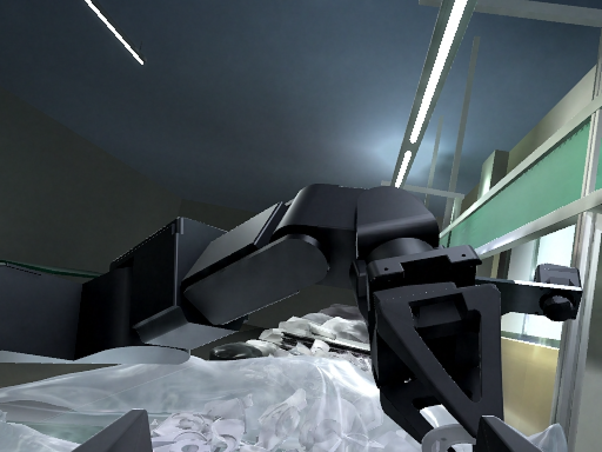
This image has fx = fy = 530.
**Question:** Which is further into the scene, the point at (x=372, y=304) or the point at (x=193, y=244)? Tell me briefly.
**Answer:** The point at (x=193, y=244) is deeper.

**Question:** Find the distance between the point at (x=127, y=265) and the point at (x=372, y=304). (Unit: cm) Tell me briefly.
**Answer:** It comes to 33.0 centimeters.

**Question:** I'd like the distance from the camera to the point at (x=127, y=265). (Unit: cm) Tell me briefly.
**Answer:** Close to 55.7 centimeters.

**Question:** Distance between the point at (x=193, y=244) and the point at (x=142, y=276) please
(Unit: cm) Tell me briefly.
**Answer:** Just about 6.2 centimeters.

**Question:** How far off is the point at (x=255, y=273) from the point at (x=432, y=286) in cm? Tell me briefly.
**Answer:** I'd say 16.6 centimeters.

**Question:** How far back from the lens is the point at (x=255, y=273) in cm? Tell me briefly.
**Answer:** Around 41.7 centimeters.

